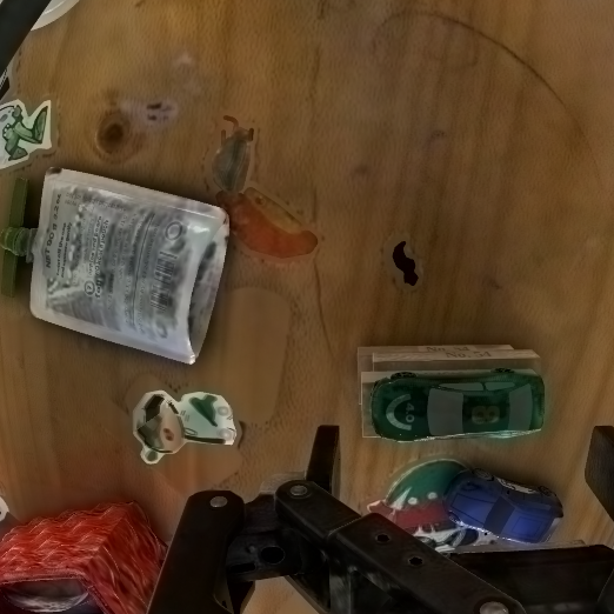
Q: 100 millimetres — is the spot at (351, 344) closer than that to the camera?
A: no
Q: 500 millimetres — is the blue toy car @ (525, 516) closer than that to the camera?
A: yes
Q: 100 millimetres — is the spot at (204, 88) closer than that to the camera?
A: no
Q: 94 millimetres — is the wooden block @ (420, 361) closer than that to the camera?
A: no
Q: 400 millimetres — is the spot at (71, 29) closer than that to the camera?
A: yes
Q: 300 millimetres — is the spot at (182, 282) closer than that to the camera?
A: yes
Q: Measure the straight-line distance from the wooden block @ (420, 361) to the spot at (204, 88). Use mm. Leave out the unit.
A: 164
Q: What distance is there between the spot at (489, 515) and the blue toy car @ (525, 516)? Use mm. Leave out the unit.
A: 19
